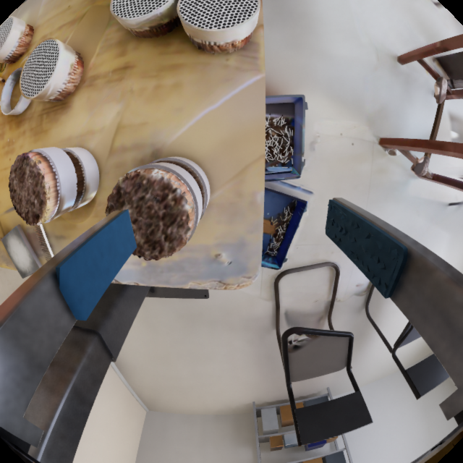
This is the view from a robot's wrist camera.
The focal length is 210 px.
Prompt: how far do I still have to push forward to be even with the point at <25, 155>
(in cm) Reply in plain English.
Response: 9.5cm.

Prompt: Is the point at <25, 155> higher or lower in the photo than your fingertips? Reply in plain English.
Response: The point at <25, 155> is higher in the photo.

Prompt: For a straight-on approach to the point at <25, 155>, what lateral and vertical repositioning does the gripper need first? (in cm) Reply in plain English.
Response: Adjust 23.7cm left and 5.6cm up.

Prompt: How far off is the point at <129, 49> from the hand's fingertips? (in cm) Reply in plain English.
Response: It's 31.8cm.

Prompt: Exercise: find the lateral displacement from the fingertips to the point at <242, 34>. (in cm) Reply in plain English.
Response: Something like 1.9cm right.

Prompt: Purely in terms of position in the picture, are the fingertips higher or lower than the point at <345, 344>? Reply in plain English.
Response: In the picture, the fingertips appear higher than the point at <345, 344>.

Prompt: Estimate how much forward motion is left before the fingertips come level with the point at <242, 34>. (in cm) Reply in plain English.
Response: Roughly 15.9cm.

